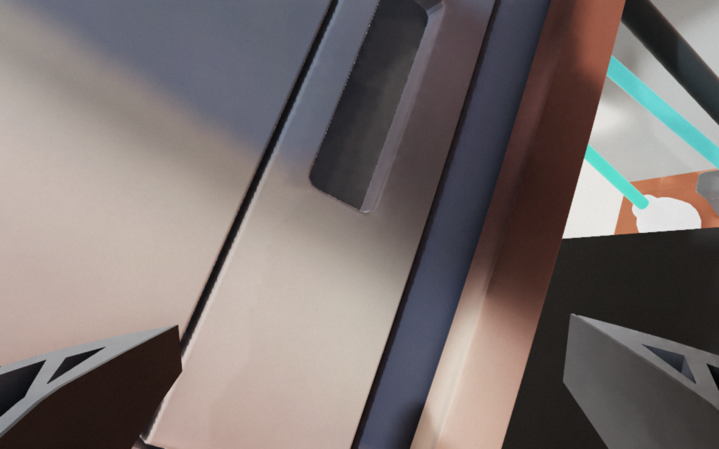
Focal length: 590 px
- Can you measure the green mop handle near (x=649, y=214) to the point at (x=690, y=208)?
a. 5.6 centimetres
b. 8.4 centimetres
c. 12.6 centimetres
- b
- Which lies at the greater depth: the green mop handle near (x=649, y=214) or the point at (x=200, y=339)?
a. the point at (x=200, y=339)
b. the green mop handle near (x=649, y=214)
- b
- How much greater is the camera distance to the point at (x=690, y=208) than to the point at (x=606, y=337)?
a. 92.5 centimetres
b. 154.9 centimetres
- a
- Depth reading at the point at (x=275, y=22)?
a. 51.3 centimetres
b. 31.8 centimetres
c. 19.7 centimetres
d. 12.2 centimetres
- c
